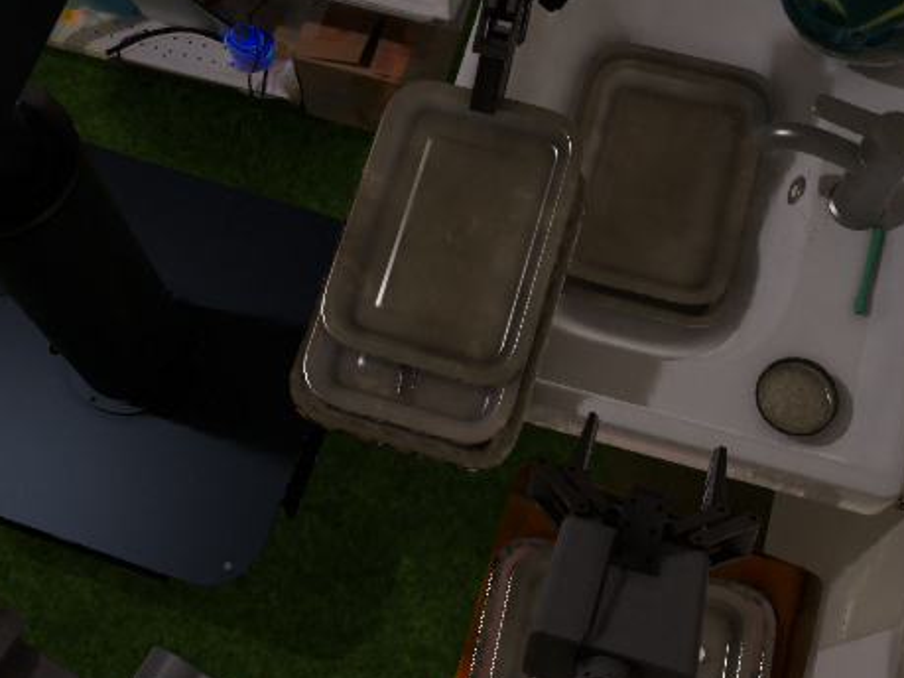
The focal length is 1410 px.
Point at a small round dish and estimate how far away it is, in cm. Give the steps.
Location: (794, 395)
Endpoints: (766, 366), (827, 427)
Span in pixels = √((827 - 766)² + (427 - 366)²) = 86 px
Real span ≈ 7.6 cm
Distance = focal length · real span / span in pixels = 1410 · 7.6 / 86 = 124.6 cm
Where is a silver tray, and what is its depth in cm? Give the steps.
Location: (406, 247)
Endpoints: (352, 201), (554, 259)
Span in pixels = √((554 - 352)² + (259 - 201)²) = 210 px
Real span ≈ 18.6 cm
Distance = focal length · real span / span in pixels = 1410 · 18.6 / 210 = 124.9 cm
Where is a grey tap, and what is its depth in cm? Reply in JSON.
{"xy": [869, 194], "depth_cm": 129.5}
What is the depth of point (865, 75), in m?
1.427
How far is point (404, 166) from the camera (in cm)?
128.6
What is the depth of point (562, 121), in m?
1.268
